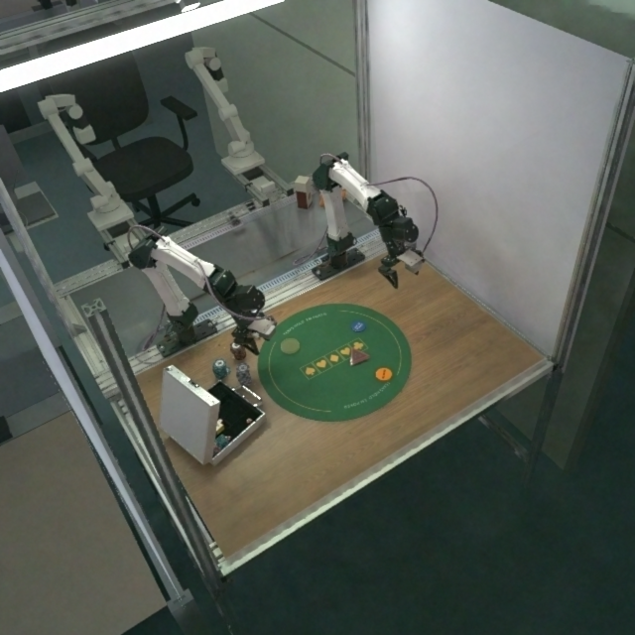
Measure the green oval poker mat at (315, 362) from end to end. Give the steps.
Physical size ≈ 48.4 cm
Opposite edges: (257, 362), (411, 362)
Apparent size = 411 - 257 = 154 px
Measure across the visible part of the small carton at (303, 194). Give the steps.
Physical size ≈ 13.4 cm
Opposite edges: (301, 175), (305, 209)
Apparent size = sqrt((305 - 301)^2 + (209 - 175)^2) = 34 px
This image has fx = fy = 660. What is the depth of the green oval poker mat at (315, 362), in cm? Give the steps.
Depth = focal length * physical size / apparent size = 660 * 48.4 / 154 = 207.4 cm
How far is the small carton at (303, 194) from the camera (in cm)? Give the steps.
Depth = focal length * physical size / apparent size = 660 * 13.4 / 34 = 260.1 cm
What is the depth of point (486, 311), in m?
2.25
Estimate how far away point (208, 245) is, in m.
2.56
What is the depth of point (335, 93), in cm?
280.6
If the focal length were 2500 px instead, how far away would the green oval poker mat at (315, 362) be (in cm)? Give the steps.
Depth = focal length * physical size / apparent size = 2500 * 48.4 / 154 = 785.7 cm
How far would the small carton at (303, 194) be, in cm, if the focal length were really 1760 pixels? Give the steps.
Depth = focal length * physical size / apparent size = 1760 * 13.4 / 34 = 693.6 cm
